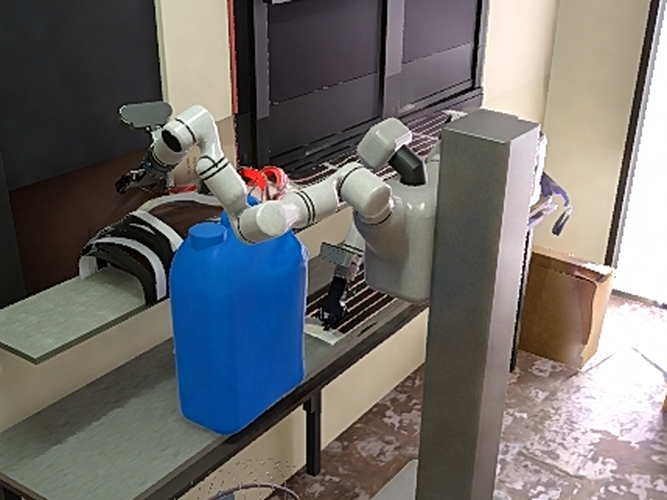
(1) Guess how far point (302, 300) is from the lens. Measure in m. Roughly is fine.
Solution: 1.9
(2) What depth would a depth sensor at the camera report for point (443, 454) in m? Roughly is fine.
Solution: 2.0
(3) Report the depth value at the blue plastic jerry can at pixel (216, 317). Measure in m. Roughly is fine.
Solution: 1.7
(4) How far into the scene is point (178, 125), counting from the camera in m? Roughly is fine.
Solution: 1.5
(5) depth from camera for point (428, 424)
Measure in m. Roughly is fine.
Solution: 2.0
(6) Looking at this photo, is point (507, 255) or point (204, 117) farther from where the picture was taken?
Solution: point (507, 255)
